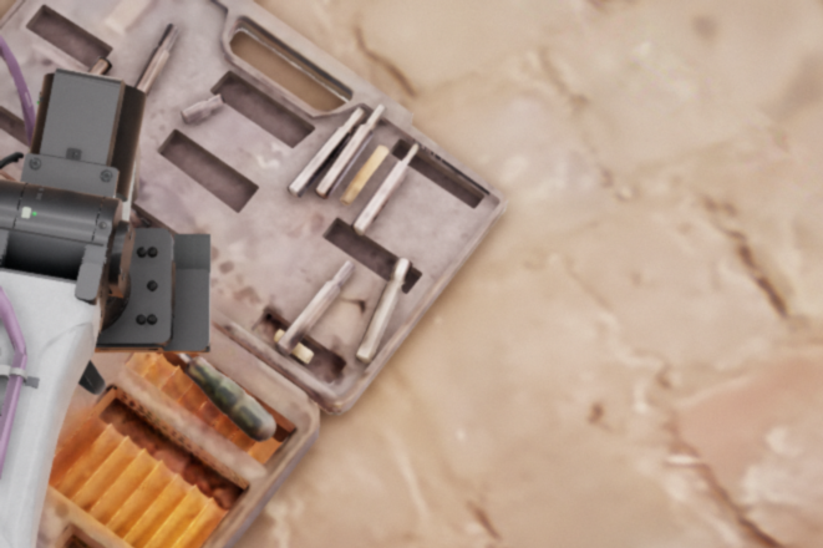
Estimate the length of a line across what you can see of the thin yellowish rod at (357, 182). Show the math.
Physical span ≈ 4.7 cm
Edges: (343, 204), (384, 146)
Span in the image = √((384 − 343)² + (204 − 146)²) = 71 px
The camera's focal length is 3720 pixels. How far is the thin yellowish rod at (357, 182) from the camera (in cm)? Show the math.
Depth = focal length × physical span / span in the image = 3720 × 4.7 / 71 = 246.3 cm
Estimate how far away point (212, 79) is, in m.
2.431
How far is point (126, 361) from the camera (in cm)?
235.0
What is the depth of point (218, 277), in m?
2.384
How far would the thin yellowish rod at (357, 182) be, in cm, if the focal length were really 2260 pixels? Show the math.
Depth = focal length × physical span / span in the image = 2260 × 4.7 / 71 = 149.6 cm
